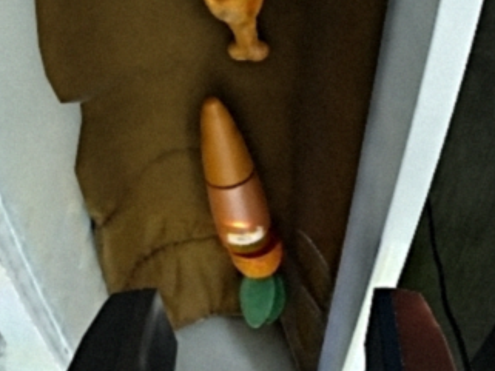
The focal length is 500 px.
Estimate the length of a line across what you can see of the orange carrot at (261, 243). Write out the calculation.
Real size ≈ 3.4 cm
Edge pixels: (230, 253), (280, 238)
Apparent size = √((280 − 230)² + (253 − 238)²) = 52 px
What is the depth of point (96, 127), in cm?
24.3
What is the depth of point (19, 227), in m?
0.182
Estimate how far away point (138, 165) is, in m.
0.281
